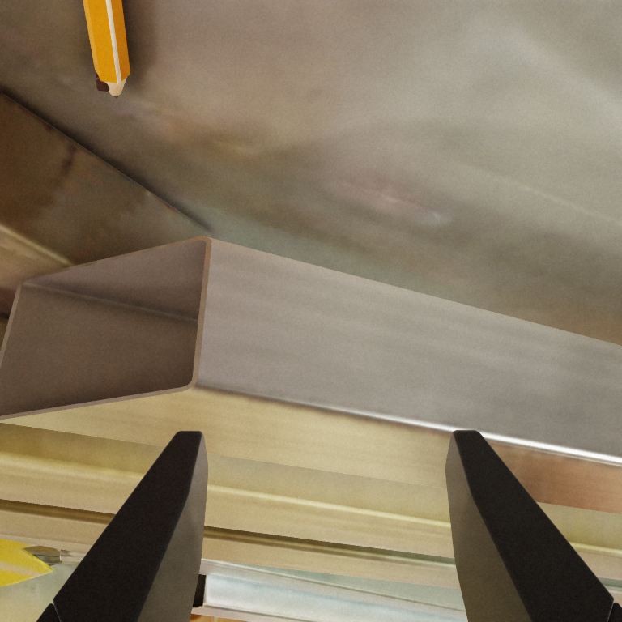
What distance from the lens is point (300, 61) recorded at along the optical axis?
7.82 inches

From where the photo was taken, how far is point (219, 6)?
0.604 feet

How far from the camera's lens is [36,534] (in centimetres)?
36.4

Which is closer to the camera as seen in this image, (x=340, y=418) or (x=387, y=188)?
(x=340, y=418)

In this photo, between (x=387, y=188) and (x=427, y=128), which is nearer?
(x=427, y=128)

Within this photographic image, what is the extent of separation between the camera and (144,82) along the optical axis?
0.21m

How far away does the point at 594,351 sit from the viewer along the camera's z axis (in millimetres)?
236

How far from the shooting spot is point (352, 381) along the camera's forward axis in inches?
7.41

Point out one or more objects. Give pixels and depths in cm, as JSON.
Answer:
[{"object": "orange pencil", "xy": [105, 46], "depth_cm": 18.5}]

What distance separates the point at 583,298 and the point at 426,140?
12.4 centimetres

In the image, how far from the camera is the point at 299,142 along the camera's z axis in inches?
8.90

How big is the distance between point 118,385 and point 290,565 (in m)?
0.27

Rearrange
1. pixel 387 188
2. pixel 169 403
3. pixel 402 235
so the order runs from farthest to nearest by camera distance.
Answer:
pixel 402 235 > pixel 387 188 > pixel 169 403

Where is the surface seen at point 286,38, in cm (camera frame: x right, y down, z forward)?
(-0.7, -7.6, 19.2)

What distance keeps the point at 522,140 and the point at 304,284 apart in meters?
0.09

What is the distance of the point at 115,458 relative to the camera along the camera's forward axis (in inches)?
9.00

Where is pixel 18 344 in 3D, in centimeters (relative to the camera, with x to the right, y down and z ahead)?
(-8.5, 1.0, 20.1)

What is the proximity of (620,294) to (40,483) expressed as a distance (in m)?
0.24
